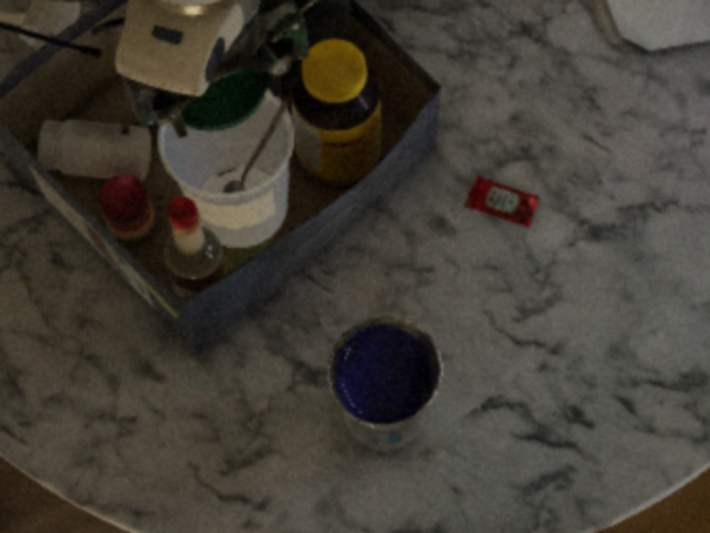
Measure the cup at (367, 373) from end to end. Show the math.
True size ≈ 9.3 cm
Edge pixels: (329, 355), (430, 403)
Size in pixels = √((430 − 329)² + (403 − 355)²) = 112 px
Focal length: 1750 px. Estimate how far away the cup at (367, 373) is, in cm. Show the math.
Distance from the camera = focal length × true size ÷ size in pixels = 1750 × 9.3 ÷ 112 = 145.3 cm
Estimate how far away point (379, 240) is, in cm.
162.5
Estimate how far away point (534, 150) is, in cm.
166.8
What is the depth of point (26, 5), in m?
1.697
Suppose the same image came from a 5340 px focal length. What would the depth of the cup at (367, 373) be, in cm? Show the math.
Distance from the camera = focal length × true size ÷ size in pixels = 5340 × 9.3 ÷ 112 = 443.4 cm
